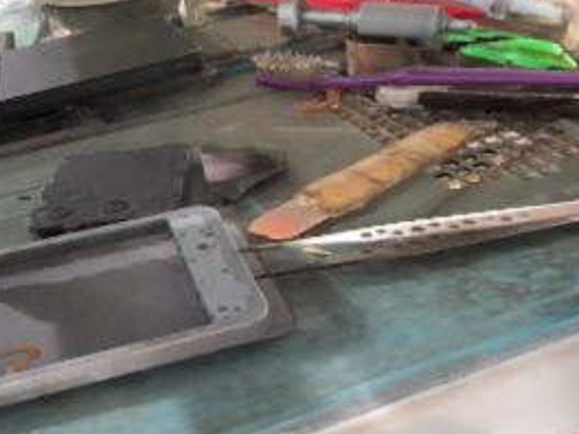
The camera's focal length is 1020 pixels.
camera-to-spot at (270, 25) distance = 493 mm
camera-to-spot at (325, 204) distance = 330 mm
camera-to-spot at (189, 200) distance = 352 mm
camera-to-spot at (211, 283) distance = 280 mm
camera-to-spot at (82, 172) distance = 373 mm
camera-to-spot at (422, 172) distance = 354 mm
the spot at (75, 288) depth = 299 mm
